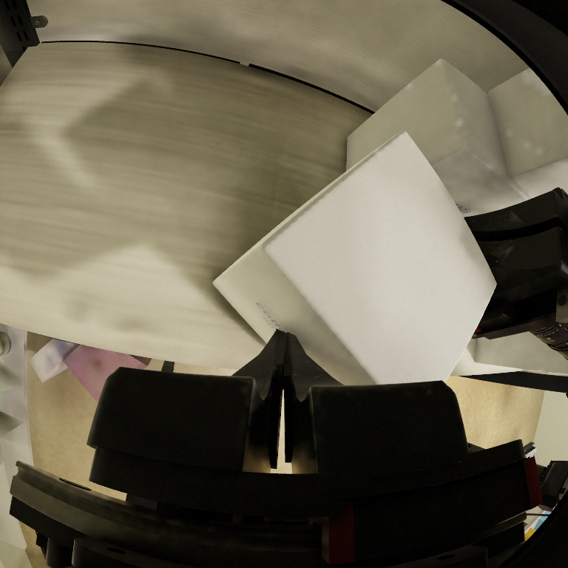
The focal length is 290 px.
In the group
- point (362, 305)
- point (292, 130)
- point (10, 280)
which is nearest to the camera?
point (362, 305)

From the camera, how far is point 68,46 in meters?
0.18

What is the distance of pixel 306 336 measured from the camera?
121 mm

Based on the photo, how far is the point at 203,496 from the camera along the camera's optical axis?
0.95 inches

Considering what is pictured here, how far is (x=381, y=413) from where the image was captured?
0.102ft

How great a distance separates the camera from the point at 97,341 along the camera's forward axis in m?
0.19

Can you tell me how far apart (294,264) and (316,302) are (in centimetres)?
1.4

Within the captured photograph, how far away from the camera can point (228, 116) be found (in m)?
0.24

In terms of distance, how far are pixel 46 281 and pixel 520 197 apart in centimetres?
37.5

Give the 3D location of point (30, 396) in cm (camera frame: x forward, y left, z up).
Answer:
(112.4, 144.5, -63.9)

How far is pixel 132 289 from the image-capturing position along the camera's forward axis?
0.20m

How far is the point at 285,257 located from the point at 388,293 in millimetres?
41

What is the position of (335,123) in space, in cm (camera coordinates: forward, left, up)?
(27.7, -5.5, 17.2)

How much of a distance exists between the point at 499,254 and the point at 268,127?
22.5cm

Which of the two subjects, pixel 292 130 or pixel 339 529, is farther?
pixel 292 130

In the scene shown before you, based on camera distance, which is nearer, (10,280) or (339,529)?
(339,529)

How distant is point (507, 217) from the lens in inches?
5.00

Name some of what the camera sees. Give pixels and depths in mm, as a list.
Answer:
- white box (387, 264): 100 mm
